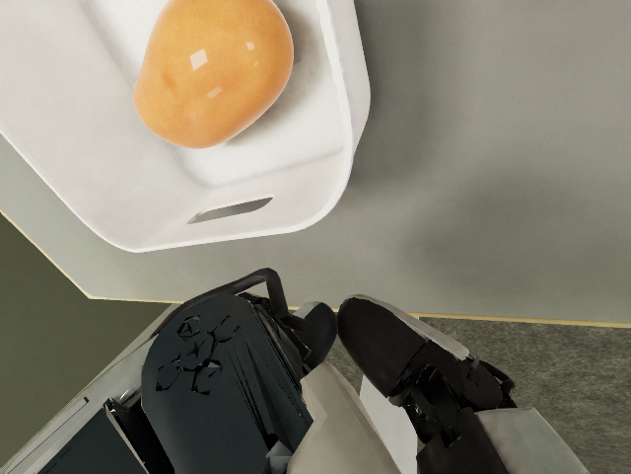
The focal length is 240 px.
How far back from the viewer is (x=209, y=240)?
0.13 meters

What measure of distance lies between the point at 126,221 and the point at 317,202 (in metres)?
0.16

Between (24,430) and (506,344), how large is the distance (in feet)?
6.00

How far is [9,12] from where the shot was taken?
5.72 inches

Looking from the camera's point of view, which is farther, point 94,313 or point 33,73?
point 94,313

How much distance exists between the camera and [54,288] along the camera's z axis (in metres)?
0.74

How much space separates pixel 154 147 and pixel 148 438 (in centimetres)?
23.9

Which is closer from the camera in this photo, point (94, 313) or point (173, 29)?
point (173, 29)

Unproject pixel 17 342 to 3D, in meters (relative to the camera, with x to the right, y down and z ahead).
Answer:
(-0.820, 0.289, 0.668)

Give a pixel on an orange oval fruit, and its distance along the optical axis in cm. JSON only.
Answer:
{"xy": [189, 82], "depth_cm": 12.1}

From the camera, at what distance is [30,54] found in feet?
0.50

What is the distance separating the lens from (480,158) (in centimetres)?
14.8

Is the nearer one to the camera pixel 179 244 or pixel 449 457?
pixel 449 457

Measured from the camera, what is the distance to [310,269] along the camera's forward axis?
252 mm

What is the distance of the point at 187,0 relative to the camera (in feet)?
0.36

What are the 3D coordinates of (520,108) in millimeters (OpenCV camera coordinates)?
(109, -68, 129)

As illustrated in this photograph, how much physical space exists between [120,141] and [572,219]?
318 mm

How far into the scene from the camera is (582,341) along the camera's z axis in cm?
105.9
